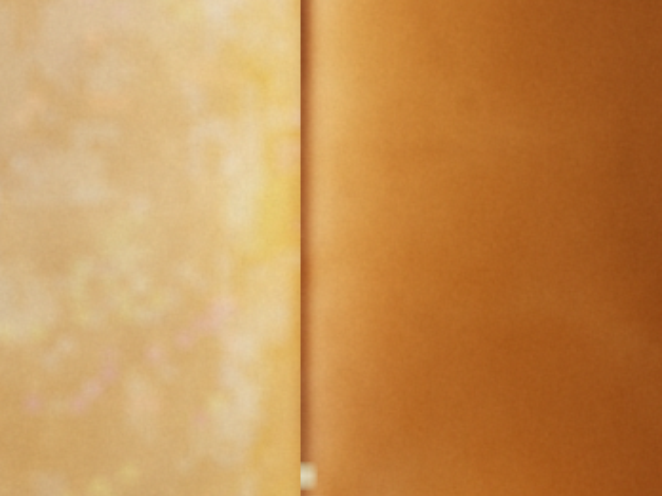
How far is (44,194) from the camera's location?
32.2 cm

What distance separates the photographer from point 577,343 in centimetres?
26.0

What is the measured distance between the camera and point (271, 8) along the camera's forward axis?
13.45 inches

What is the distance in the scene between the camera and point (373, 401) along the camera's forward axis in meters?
0.464

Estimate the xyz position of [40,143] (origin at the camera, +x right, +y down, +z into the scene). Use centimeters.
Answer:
(-18.5, -8.0, 30.4)

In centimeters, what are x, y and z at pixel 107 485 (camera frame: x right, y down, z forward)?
(-17.6, 17.6, 46.5)

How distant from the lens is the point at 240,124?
0.377 m

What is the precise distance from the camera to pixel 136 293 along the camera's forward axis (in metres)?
0.396

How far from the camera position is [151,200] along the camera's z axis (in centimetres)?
36.5

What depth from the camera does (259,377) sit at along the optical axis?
1.726 ft

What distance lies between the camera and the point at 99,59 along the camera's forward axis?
0.972 feet

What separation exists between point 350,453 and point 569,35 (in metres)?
0.469

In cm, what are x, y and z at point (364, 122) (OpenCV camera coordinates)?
(3.2, -11.3, 34.5)
